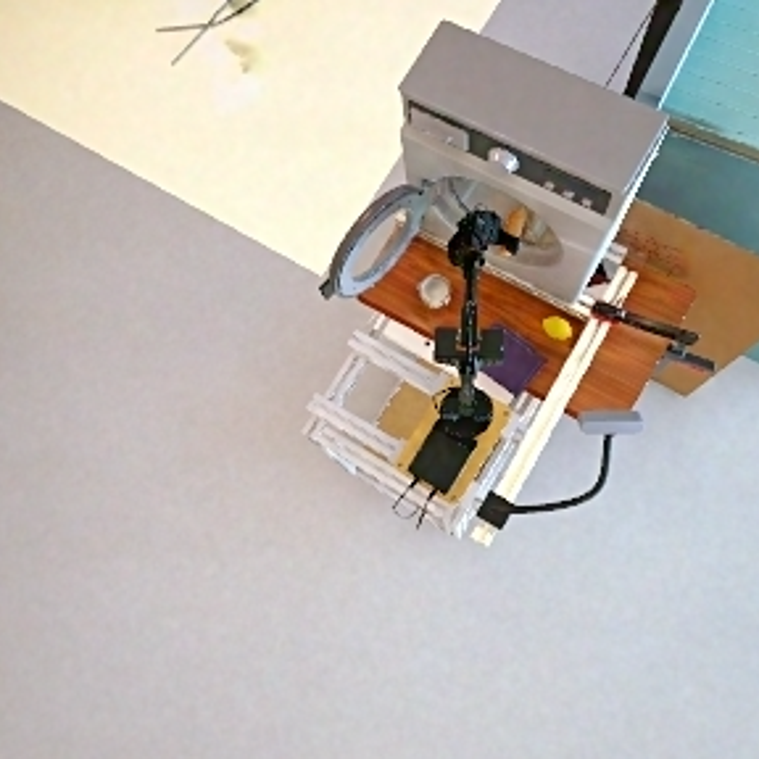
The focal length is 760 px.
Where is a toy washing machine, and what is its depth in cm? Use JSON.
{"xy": [557, 140], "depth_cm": 113.3}
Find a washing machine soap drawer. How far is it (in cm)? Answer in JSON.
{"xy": [417, 119], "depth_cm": 123.3}
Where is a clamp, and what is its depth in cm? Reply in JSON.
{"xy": [615, 320], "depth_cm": 149.7}
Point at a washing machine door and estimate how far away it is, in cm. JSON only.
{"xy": [351, 262], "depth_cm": 135.9}
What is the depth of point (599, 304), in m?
1.511
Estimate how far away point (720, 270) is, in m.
1.488
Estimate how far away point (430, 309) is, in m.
1.607
